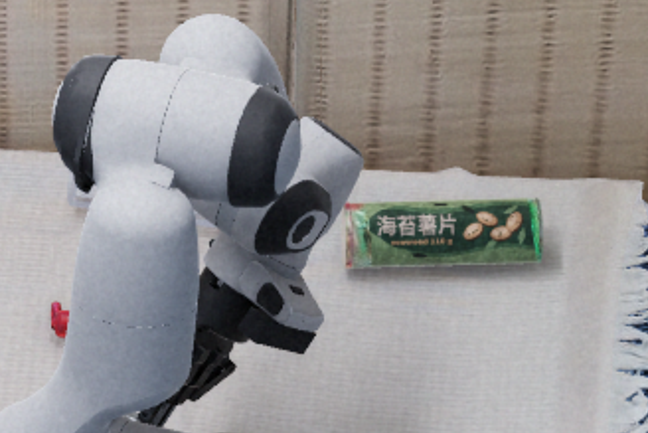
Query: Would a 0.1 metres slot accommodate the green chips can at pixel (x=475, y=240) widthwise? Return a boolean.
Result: True
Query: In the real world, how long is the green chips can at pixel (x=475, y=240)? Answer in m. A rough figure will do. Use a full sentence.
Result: Measured end to end, the green chips can at pixel (x=475, y=240) is approximately 0.2 metres.
